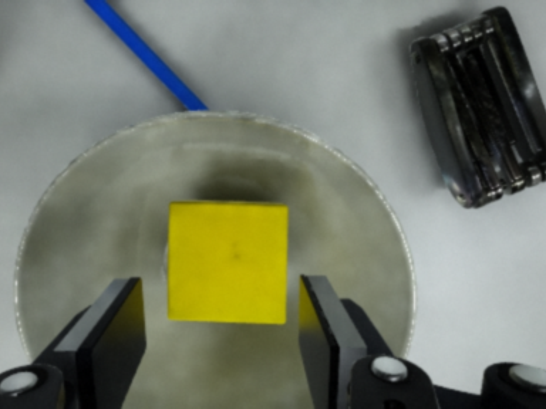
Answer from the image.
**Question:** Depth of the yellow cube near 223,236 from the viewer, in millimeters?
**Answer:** ~164 millimeters

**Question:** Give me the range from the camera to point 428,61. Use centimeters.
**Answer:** ~19.6 centimeters

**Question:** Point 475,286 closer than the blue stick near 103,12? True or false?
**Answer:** false

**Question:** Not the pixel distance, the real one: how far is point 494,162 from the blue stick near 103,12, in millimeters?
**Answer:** ~223 millimeters

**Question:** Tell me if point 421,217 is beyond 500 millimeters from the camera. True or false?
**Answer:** false

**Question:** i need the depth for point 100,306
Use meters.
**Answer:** ~0.085 meters

